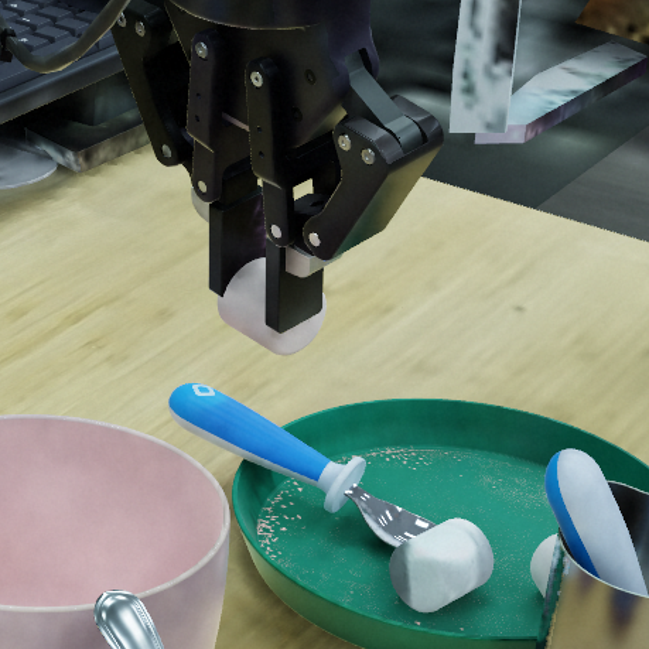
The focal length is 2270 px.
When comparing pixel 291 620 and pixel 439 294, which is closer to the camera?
pixel 291 620

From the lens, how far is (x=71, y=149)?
48.05 inches

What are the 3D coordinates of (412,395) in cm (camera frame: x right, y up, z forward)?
(4.0, -3.2, 103.0)

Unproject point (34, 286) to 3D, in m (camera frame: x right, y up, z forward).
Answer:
(-0.141, 0.018, 1.097)

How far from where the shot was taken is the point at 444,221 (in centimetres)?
121.6

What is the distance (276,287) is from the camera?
763mm

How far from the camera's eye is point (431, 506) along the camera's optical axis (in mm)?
931

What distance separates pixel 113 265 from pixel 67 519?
0.33 meters

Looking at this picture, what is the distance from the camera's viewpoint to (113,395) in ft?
3.29

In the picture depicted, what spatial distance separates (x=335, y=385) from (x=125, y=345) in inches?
3.95

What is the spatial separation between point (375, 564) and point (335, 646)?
54 millimetres

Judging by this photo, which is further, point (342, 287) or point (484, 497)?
point (342, 287)

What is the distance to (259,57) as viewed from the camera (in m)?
0.71

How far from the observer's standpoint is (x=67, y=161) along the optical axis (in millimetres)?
1227

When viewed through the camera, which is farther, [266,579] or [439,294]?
[439,294]

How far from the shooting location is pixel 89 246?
3.754 ft

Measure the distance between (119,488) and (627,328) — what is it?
0.39 m

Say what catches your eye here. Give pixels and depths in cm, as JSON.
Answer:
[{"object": "white marshmallow", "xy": [422, 584], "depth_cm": 85.2}, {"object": "utensil", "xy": [567, 498], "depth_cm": 74.9}]
